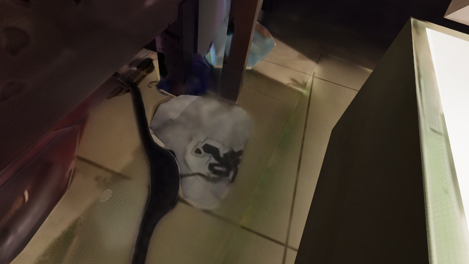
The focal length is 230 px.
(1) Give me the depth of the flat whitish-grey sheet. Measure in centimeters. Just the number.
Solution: 44.0
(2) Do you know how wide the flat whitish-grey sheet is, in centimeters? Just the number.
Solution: 16.9
